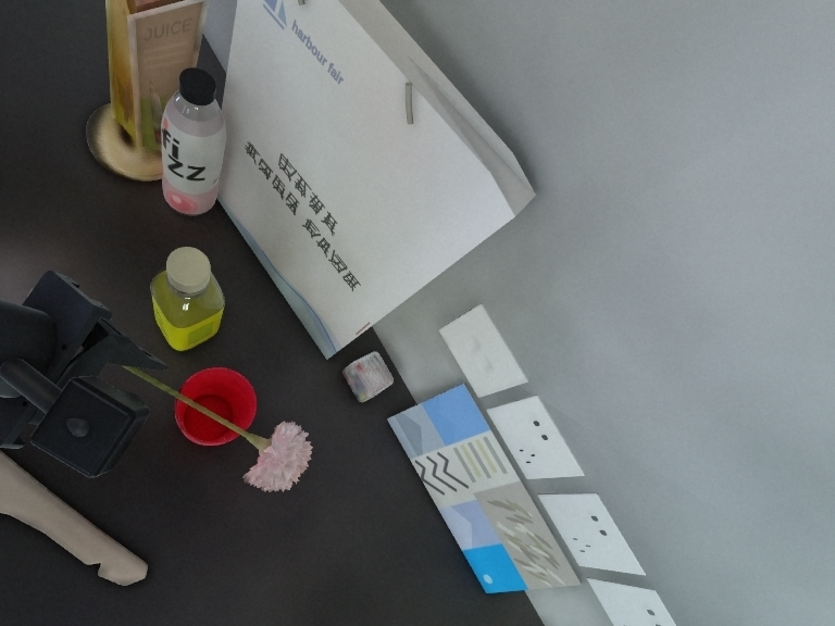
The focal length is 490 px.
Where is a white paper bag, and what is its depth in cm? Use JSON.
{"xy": [353, 109], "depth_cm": 37.1}
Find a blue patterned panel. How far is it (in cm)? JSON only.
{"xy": [473, 487], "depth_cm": 57.0}
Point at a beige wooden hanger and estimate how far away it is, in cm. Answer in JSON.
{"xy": [33, 501], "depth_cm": 44.1}
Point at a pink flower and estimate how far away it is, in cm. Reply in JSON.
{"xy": [293, 459], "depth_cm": 45.0}
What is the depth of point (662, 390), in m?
0.355
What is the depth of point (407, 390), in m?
0.650
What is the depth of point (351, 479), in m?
0.580
